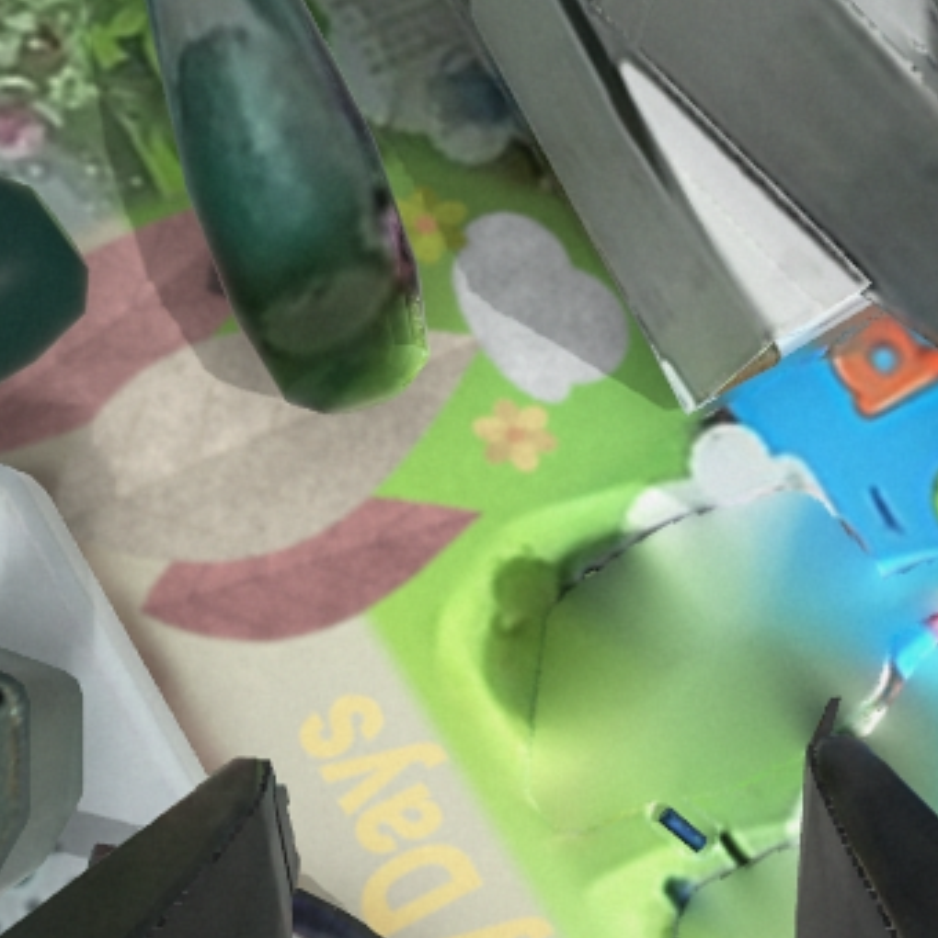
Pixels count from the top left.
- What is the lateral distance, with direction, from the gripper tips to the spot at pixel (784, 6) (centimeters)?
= right by 2.3
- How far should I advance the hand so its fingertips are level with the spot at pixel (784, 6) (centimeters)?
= 7.4
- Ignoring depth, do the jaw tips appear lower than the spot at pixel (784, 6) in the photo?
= yes
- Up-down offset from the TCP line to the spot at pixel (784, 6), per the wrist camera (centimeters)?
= up by 4.7
